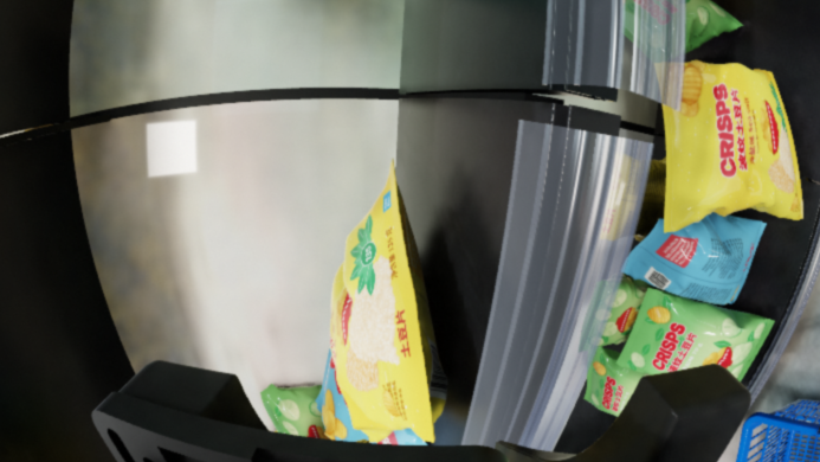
i need the depth for the yellow snack bag at [735, 140]
263 millimetres.

Compute the distance along the gripper's forward axis from the finger tips to the large yellow chip bag at [381, 360].
78 millimetres.

How far ahead along the tool axis is the surface at [195, 46] from the TCP?
224 millimetres.

To line the hand up with the surface at [195, 46], how far left or right, and how far up or down?
Left by 251 millimetres, up by 243 millimetres.

Is the surface at [161, 40] less than 200 millimetres from where the fingers end?
No.

Which side of the fingers is the yellow snack bag at [735, 140] on, and how far over?
Right by 321 millimetres.

Measure the gap from the fingertips to the surface at [296, 38].
381 millimetres.

